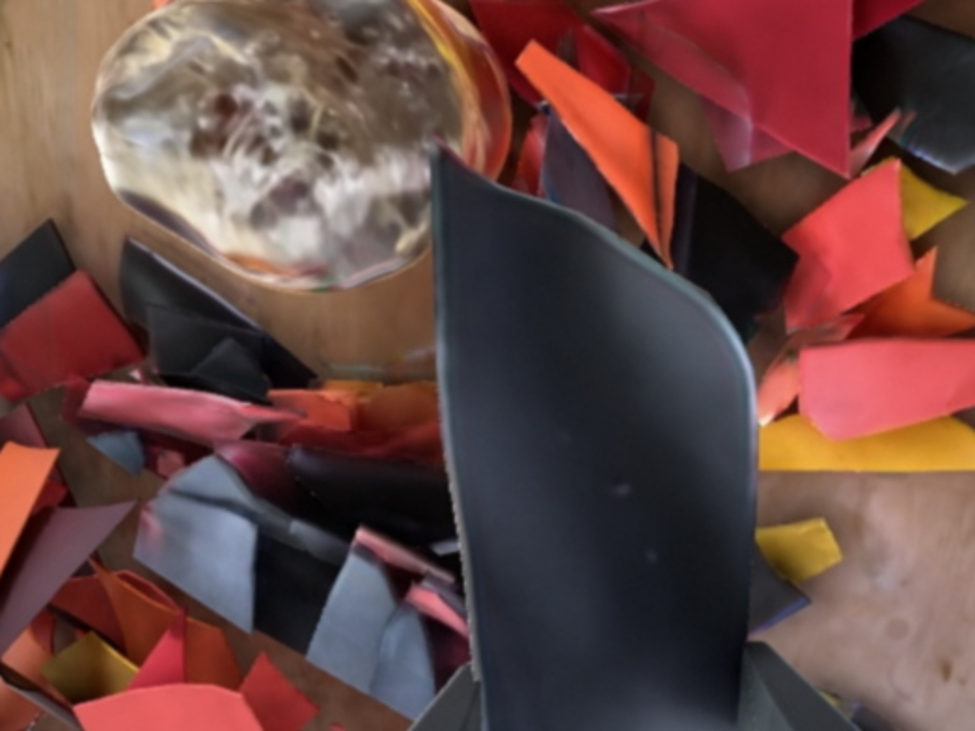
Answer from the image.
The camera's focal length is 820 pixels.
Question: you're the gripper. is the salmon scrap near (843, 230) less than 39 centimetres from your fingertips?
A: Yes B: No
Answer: A

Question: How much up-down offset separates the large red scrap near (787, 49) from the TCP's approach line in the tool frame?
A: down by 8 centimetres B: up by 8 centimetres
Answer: B

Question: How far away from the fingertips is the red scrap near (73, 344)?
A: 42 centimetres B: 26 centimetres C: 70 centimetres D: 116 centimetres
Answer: B

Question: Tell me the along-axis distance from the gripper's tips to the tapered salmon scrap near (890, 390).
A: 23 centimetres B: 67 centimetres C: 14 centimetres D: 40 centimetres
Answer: C

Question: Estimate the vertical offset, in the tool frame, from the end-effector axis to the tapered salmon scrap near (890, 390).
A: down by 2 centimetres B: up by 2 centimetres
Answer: A

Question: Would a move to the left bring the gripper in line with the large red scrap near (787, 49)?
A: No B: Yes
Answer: A

